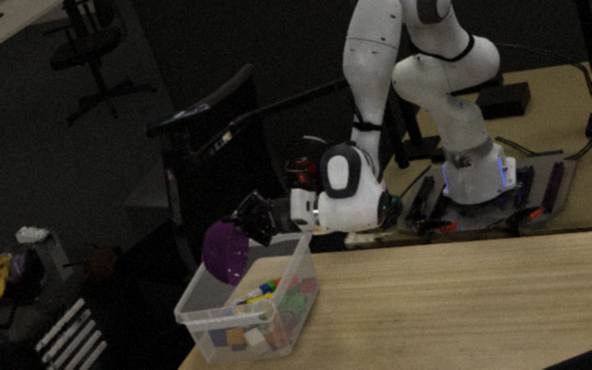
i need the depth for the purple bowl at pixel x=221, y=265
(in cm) 234 centimetres.
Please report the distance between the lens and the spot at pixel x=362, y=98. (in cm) 234 centimetres.
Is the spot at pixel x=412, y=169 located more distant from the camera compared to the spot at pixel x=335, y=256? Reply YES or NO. YES.
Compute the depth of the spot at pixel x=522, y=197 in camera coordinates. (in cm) 268 centimetres.
